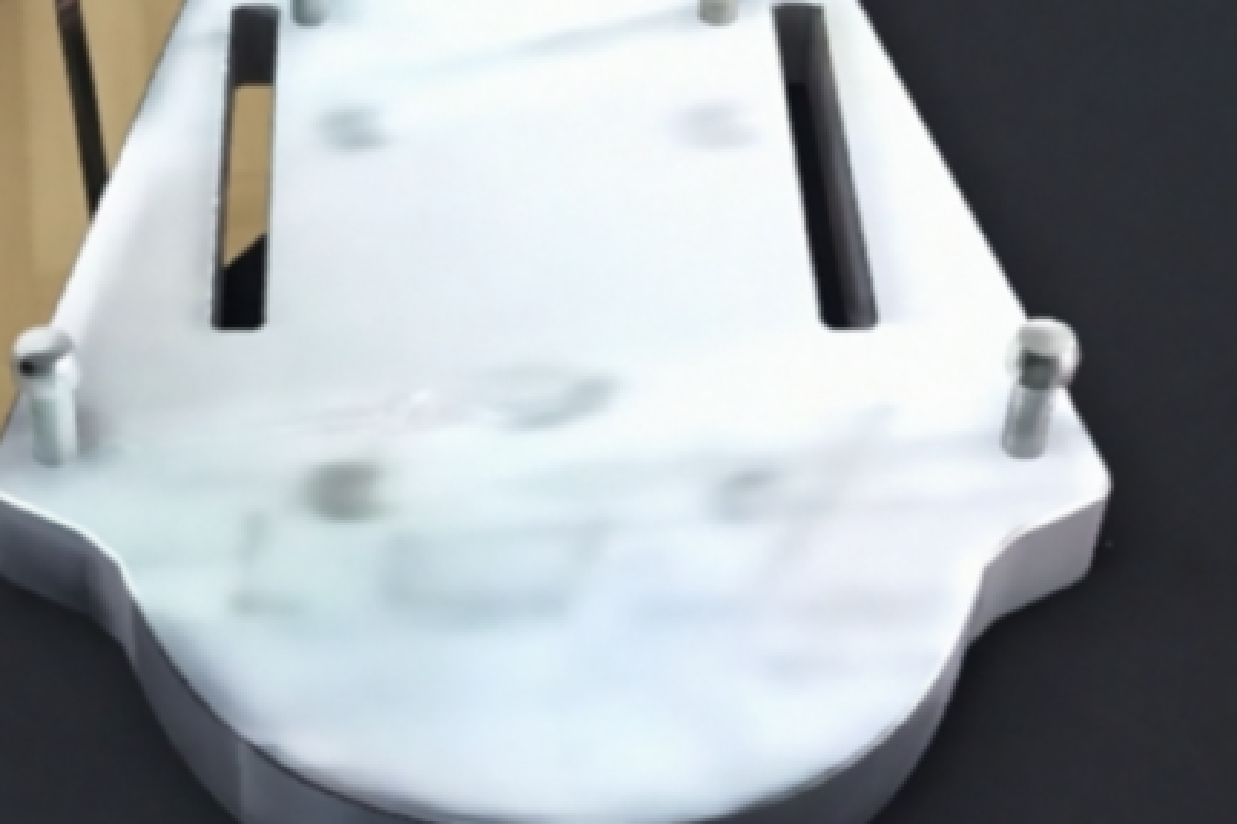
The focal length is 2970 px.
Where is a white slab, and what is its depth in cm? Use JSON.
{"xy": [730, 564], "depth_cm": 48.2}
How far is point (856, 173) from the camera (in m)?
0.552
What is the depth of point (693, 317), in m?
0.525
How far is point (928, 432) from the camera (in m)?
0.503
